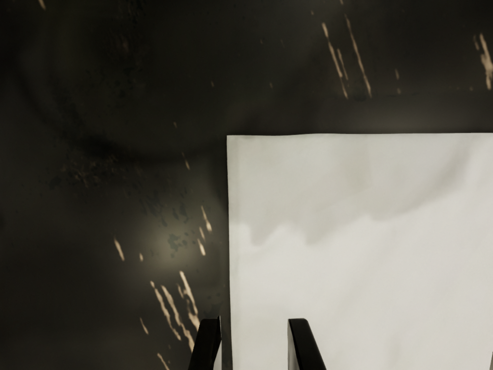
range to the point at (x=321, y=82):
14.2cm
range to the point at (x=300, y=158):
14.7cm
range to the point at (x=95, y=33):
13.8cm
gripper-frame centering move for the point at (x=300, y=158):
2.7cm right / 6.3cm up
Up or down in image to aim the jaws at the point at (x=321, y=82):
Up
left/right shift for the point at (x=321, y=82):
3.8cm right
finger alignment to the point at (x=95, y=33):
8.2cm left / 12.8cm up
